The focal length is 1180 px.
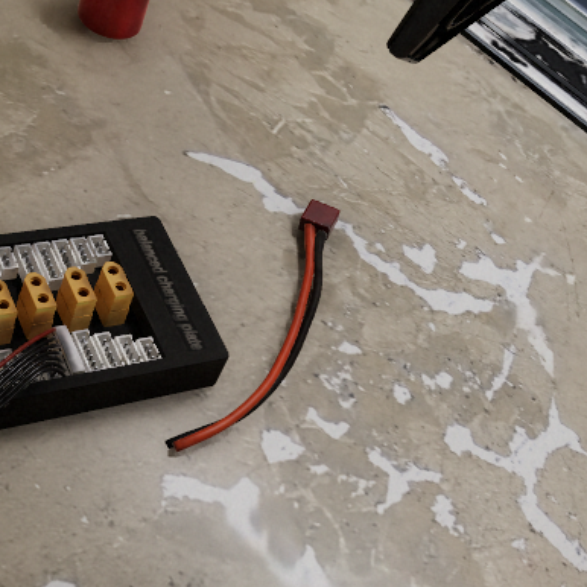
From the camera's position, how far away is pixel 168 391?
0.406m

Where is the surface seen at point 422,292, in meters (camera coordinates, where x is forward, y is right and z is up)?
(0.487, 0.053, 0.000)

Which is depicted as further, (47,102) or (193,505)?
(47,102)

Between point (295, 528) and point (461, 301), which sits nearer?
point (295, 528)

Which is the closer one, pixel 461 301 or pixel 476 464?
pixel 476 464

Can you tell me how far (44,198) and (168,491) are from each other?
0.132m

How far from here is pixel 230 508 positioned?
1.272ft

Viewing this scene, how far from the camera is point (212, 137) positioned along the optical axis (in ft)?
1.657

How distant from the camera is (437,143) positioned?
0.557 metres

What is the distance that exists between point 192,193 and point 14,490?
15.9 cm

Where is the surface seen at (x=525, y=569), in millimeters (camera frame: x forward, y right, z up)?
(413, 81, -96)

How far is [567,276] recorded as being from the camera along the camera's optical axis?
1.725 feet

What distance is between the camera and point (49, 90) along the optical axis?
0.490m

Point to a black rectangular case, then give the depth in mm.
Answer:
(107, 321), 403 mm

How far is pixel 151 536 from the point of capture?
0.371 metres

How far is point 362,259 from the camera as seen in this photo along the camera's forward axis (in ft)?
1.600

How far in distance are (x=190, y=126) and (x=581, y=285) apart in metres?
0.184

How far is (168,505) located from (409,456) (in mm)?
96
